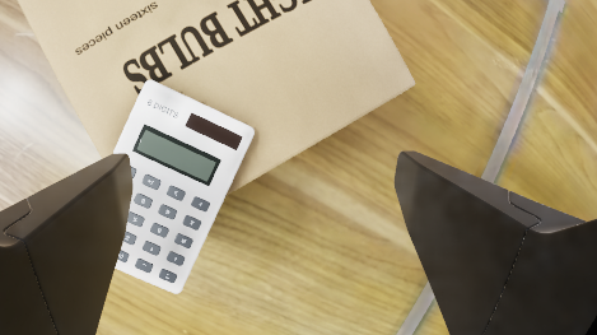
[request] If the end effector should aim straight at the cardboard packing box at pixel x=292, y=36, what in-plane move is needed, in mm? Positive means right and down.
[reply] (19, -14)
[request] For alignment with the white calculator, how should the TCP move across and up or down in its own frame, in mm? Count right and down as positive.
[reply] (-31, 44)
[request] Along the direction of approach, how far does the cardboard packing box lie ahead of the tips, in mm?
[reply] 109
[request] how much left or right till im lined up with the spot at pixel x=201, y=240
I need it in mm. Positive means right.
[reply] -25
[request] How far ahead of the fingertips is the white calculator, measured along the gripper's pointing direction, in mm?
[reply] 73
[request] find the forward offset of the spot at pixel x=201, y=240 from the fingertips along the gripper's axis
I need it in mm.
[reply] 65
